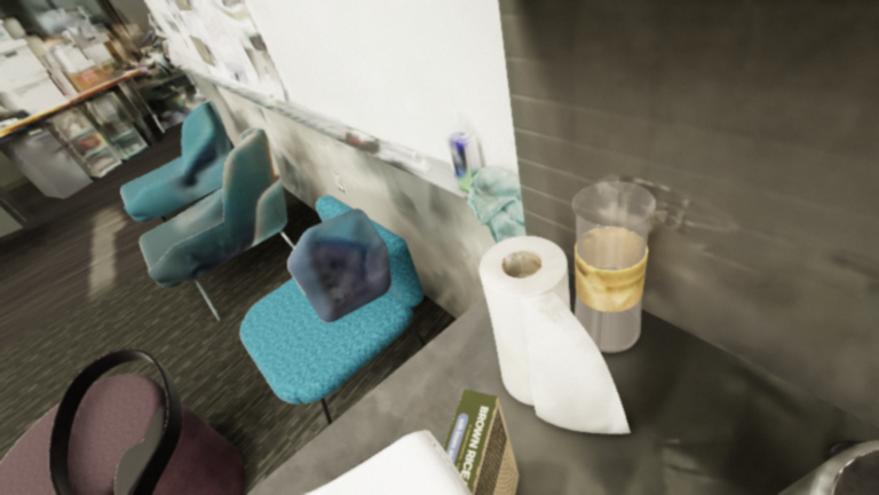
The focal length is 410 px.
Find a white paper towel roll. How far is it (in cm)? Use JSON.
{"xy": [528, 283], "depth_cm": 40.6}
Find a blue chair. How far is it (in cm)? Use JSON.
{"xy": [317, 344], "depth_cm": 124.2}
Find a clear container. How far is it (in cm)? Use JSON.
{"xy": [615, 211], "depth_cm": 49.5}
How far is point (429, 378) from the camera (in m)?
0.590
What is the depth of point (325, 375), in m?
1.153
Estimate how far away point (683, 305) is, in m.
0.535
